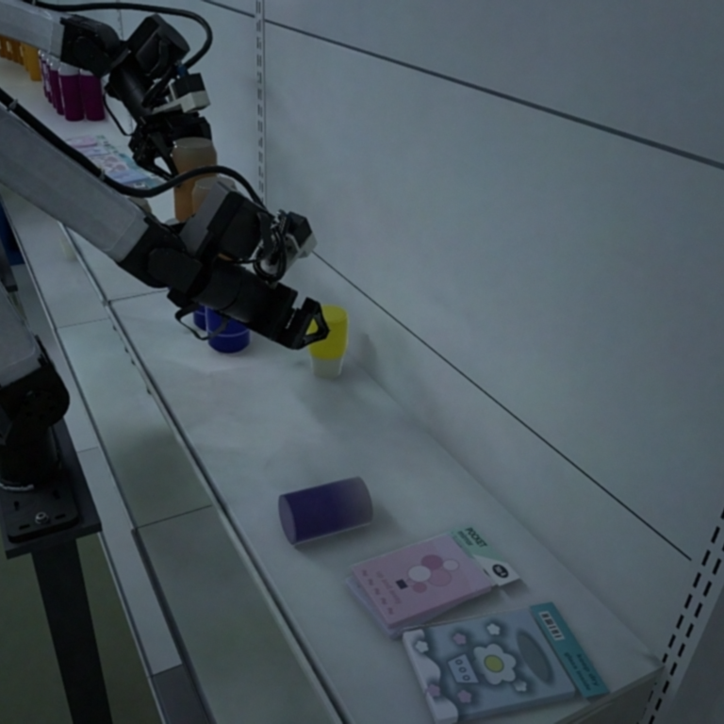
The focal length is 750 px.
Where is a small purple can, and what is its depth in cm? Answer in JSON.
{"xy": [305, 518], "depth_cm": 74.6}
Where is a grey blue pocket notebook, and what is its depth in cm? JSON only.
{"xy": [534, 651], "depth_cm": 65.3}
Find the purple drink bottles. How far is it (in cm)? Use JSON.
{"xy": [73, 111], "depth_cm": 222.0}
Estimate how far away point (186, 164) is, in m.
1.05
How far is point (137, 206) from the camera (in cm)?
74.5
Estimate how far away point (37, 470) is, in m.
0.80
